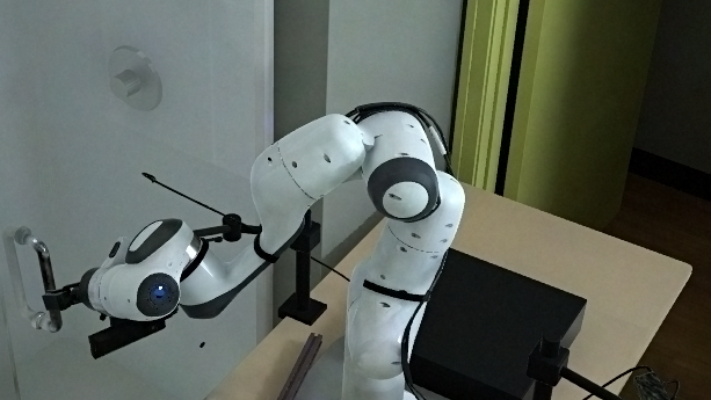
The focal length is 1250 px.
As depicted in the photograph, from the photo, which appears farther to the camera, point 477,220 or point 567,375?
point 477,220

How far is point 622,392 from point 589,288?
917 mm

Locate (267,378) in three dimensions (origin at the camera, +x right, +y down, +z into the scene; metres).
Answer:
(-0.180, 0.364, 2.539)

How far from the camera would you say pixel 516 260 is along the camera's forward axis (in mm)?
2907

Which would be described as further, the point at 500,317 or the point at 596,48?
the point at 596,48

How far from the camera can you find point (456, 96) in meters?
3.233

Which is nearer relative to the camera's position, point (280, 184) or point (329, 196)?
point (280, 184)

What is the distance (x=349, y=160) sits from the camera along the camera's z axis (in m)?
1.873

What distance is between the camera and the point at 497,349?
252.1 cm

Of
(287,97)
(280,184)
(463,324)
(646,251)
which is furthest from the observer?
(646,251)

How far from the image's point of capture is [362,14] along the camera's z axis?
8.811ft

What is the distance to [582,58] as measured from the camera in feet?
11.468

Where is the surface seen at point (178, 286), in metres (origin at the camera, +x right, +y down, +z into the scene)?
(-0.274, 0.134, 1.922)

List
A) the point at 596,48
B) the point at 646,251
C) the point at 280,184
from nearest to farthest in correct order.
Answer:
the point at 280,184 → the point at 646,251 → the point at 596,48

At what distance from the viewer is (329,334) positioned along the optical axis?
265.9 cm

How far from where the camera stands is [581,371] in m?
2.614

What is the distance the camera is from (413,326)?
205.0cm

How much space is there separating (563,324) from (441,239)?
2.340 feet

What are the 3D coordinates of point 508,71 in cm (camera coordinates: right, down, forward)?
(39.3, -33.1, 324.0)

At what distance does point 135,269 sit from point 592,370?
3.637 ft

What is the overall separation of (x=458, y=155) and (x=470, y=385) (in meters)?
0.965

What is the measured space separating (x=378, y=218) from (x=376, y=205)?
1.254 metres

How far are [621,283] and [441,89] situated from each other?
67.5 cm
